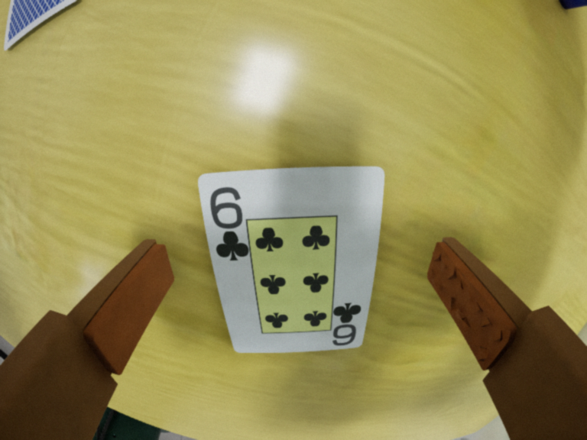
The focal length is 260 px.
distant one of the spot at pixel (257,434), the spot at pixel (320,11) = spot at pixel (257,434)
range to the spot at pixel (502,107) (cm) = 7.2
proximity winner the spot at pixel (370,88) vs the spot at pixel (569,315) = spot at pixel (370,88)
